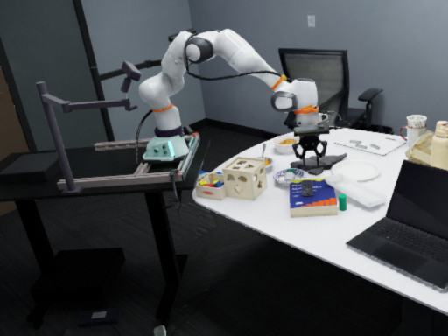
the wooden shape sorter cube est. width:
0.19 meters
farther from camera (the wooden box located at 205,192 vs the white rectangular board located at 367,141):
the white rectangular board
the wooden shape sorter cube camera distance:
1.98 meters
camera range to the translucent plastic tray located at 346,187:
1.83 meters
